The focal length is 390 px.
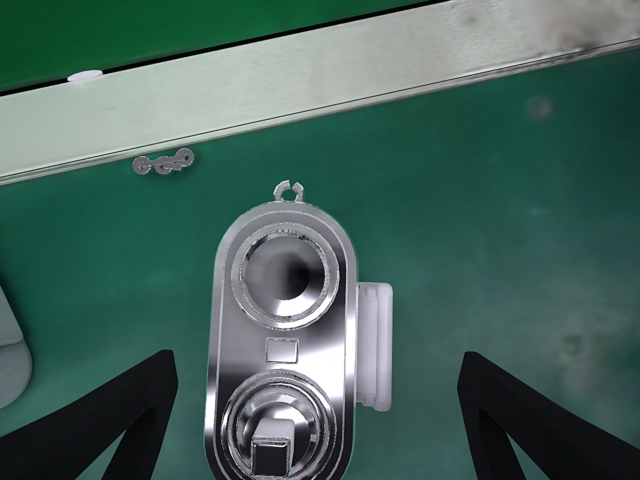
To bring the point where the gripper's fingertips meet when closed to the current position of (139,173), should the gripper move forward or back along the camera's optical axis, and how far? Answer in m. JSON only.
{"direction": "forward", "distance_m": 0.064}

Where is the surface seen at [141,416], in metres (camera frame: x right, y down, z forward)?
(-0.045, 0.045, 0.098)

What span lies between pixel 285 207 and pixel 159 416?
0.064 m

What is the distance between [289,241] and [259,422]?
0.137 ft

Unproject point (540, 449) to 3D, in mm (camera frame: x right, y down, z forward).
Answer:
(41, 38, 71)

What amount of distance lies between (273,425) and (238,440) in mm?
11

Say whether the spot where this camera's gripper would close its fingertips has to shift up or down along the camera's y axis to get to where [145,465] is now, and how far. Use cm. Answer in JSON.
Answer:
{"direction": "down", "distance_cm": 1.8}

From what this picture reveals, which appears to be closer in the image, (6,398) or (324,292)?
(324,292)

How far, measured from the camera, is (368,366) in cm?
10.3

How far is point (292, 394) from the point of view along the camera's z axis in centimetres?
8.9

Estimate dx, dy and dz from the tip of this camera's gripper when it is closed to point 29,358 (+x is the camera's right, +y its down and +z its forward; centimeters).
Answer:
(-12.5, 1.5, 5.7)

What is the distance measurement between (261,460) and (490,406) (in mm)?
53

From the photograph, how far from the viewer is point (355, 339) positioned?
94mm

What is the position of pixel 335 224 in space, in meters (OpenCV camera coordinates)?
(0.004, -0.004, 0.096)

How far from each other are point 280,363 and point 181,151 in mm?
121

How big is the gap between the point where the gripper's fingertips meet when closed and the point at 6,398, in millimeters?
139

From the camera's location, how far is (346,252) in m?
0.096

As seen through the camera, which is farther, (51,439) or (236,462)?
(236,462)

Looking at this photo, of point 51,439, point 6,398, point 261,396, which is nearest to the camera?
point 51,439

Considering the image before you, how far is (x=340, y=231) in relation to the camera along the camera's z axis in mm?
96

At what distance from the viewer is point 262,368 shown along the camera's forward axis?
93mm

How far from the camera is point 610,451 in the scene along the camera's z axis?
0.201 ft

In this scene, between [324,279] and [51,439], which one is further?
[324,279]

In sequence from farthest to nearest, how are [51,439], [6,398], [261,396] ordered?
[6,398] → [261,396] → [51,439]

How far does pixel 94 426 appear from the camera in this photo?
0.240ft

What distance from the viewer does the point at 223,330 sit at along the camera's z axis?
0.310 ft
